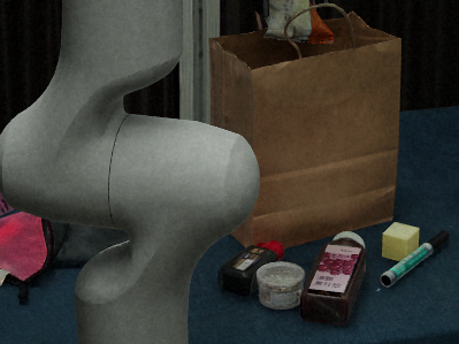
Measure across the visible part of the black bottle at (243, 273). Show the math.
Physical span ≈ 8.0 cm
Opposite edges: (223, 289), (273, 251)
Apparent span = sqrt((273 - 223)^2 + (289 - 251)^2) = 63 px
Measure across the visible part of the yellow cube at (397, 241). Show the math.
Physical span ≈ 4.6 cm
Opposite edges: (381, 241), (418, 241)
Apparent span = 418 - 381 = 37 px
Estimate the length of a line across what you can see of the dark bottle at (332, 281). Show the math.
Physical span ≈ 6.1 cm
Opposite edges: (310, 273), (358, 291)
Apparent span = sqrt((358 - 310)^2 + (291 - 273)^2) = 51 px
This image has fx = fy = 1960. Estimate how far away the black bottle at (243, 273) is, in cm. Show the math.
Depth = focal length * physical span / apparent span = 1960 * 8.0 / 63 = 248.9 cm
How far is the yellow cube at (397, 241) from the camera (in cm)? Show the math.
Depth = focal length * physical span / apparent span = 1960 * 4.6 / 37 = 243.7 cm
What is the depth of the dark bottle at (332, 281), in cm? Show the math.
Depth = focal length * physical span / apparent span = 1960 * 6.1 / 51 = 234.4 cm
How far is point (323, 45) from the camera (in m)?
2.465
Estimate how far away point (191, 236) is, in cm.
183.5
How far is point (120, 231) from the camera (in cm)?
244.4
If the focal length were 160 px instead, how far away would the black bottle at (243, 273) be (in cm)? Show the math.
Depth = focal length * physical span / apparent span = 160 * 8.0 / 63 = 20.3 cm
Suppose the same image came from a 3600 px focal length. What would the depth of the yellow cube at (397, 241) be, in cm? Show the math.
Depth = focal length * physical span / apparent span = 3600 * 4.6 / 37 = 447.6 cm
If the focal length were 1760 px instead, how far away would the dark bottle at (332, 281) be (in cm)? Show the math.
Depth = focal length * physical span / apparent span = 1760 * 6.1 / 51 = 210.5 cm
